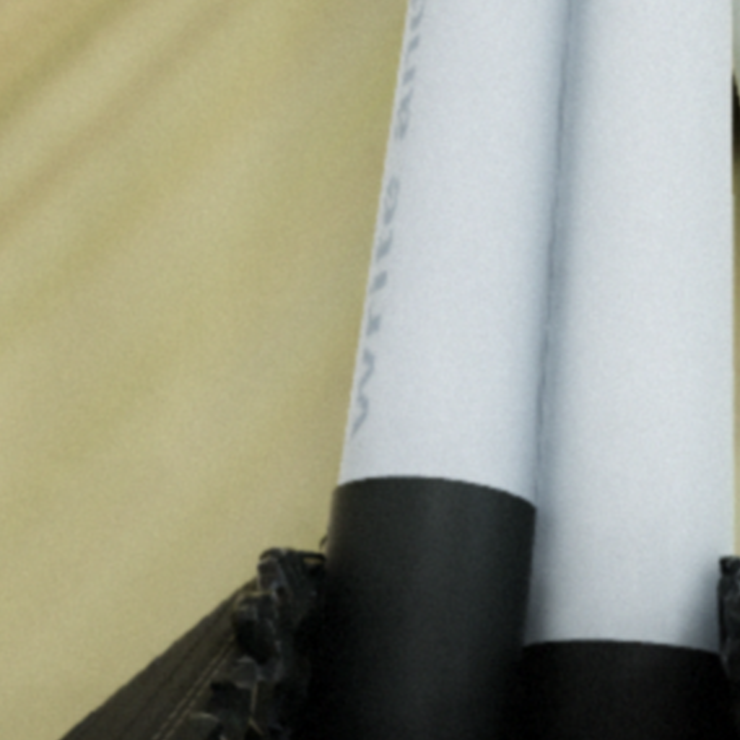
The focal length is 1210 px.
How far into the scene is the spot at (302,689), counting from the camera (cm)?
9.0 centimeters from the camera.
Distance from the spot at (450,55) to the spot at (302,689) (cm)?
Around 5.7 centimeters.
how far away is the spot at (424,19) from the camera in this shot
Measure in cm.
About 11.5 centimeters.
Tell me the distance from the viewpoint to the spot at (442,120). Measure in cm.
Approximately 10.8 centimeters.
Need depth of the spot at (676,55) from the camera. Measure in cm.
10.8 centimeters, roughly.
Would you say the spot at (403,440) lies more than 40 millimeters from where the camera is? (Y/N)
Y
